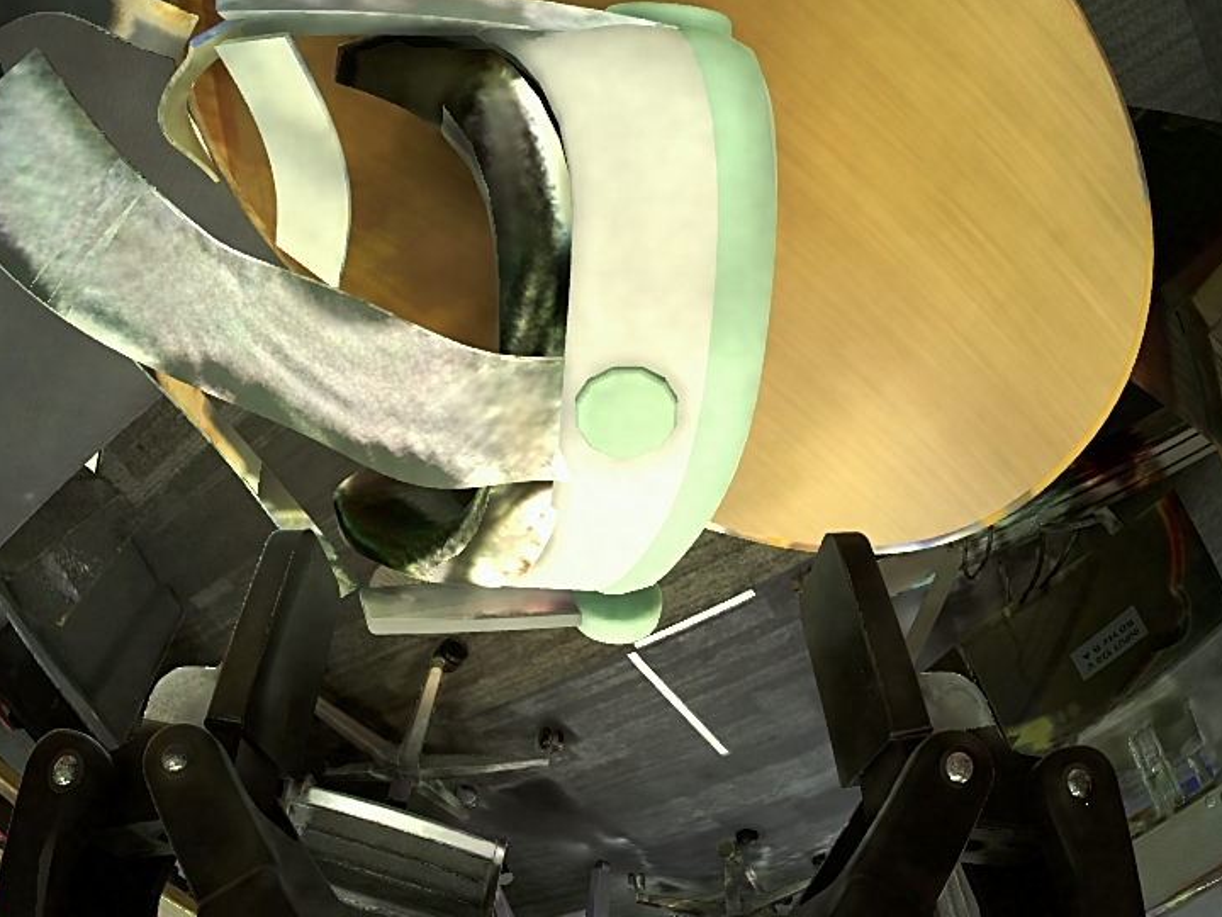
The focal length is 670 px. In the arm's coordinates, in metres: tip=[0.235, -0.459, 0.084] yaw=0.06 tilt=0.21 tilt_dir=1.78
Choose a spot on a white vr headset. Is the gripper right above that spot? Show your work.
White vr headset: pixel (567, 486)
Going straight down, the gripper lands at: (577, 403)
Offset right in the image ≈ -0.003 m
Offset up in the image ≈ -0.030 m
Image right, in the arm's axes = (cos(yaw), sin(yaw)) = (cos(0.06), sin(0.06)) = (0.998, 0.060)
Image up, in the arm's axes = (-sin(yaw), cos(yaw)) = (-0.060, 0.998)
Move = offset right × image right + offset up × image up = -0.003 × (0.998, 0.060) + (-0.030) × (-0.060, 0.998) = (-0.001, -0.030) m
Target = tip + move = (0.235, -0.459) + (-0.001, -0.030) = (0.234, -0.489) m
Distance to move = √((-0.001)² + (-0.030)²) = 0.030 m
Lined up (within 0.02 m)? 0.030 ≥ 0.02, so no
